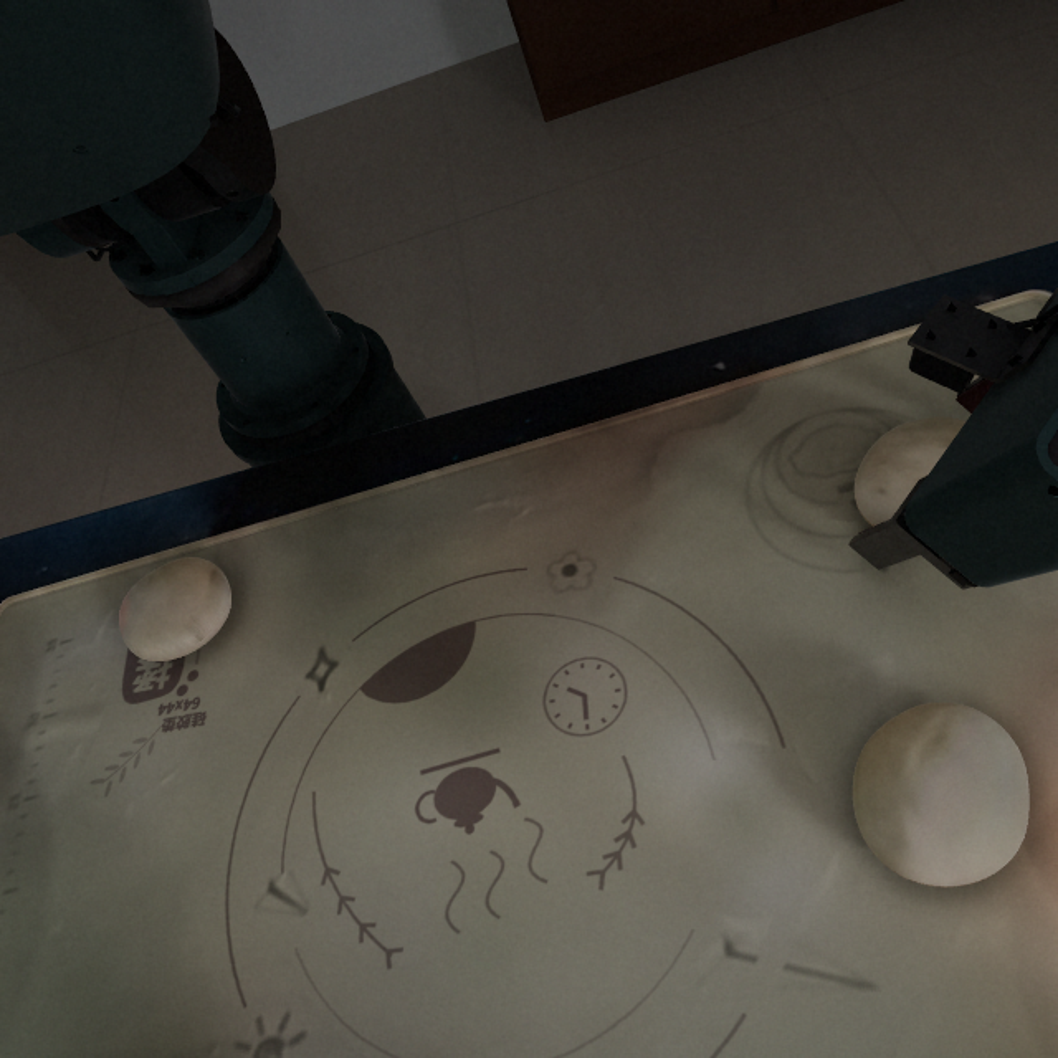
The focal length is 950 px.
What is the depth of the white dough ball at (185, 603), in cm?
49.9
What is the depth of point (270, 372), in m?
0.732
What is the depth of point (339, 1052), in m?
0.384
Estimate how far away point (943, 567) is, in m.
0.351
